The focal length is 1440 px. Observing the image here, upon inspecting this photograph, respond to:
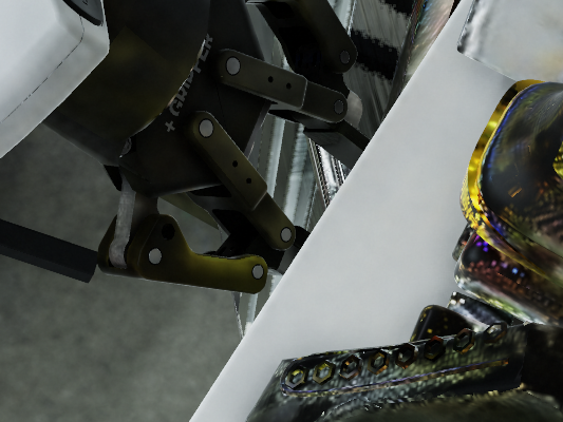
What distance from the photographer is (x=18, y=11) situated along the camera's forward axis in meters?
0.392

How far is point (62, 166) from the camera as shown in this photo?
79.15 inches

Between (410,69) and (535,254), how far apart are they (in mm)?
386

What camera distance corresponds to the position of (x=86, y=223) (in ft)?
6.471

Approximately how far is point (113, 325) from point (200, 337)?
116mm

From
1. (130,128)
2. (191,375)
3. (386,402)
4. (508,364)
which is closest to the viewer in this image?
(508,364)

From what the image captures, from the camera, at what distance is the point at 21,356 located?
187.6cm

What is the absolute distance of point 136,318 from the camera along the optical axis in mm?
1913

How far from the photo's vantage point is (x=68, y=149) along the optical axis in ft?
6.639

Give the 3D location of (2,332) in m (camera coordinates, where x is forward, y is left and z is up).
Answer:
(1.889, 0.367, -0.161)

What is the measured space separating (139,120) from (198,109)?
0.127 feet

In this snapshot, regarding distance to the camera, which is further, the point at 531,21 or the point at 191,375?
the point at 191,375

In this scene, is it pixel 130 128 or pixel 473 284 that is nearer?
pixel 473 284

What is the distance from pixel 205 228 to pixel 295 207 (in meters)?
0.714

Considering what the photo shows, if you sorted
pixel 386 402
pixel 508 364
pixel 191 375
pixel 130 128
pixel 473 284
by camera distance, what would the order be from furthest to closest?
pixel 191 375 > pixel 130 128 > pixel 473 284 > pixel 386 402 > pixel 508 364

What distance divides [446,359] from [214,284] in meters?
0.153

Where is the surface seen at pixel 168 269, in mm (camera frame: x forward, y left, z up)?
(496, 39, -20)

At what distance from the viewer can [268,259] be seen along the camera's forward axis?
1.752 feet

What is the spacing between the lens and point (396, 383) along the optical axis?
381mm

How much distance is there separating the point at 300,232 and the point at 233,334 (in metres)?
1.383

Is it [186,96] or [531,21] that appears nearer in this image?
[531,21]

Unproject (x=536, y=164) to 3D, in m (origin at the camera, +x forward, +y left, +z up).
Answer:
(0.405, -0.072, 0.013)

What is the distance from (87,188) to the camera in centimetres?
199.7
